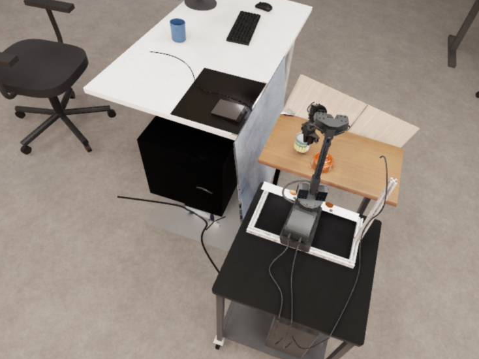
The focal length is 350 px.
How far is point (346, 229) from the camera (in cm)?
134.4
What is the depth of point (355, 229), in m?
1.329
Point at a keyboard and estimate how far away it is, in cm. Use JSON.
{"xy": [236, 35], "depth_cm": 198.1}
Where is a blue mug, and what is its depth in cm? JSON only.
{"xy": [177, 29], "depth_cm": 182.4}
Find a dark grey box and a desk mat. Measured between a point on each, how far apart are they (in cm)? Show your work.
Dark grey box: pixel (221, 108), depth ≈ 157.4 cm
Desk mat: pixel (198, 100), depth ≈ 161.6 cm
Gap in the image plane ≈ 12.6 cm
Depth gap = 161.6 − 157.4 = 4.2 cm
Straight-line distance = √(gap in the image plane² + depth gap²) = √(12.6² + 4.2²) = 13.3 cm
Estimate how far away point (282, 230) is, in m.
1.259
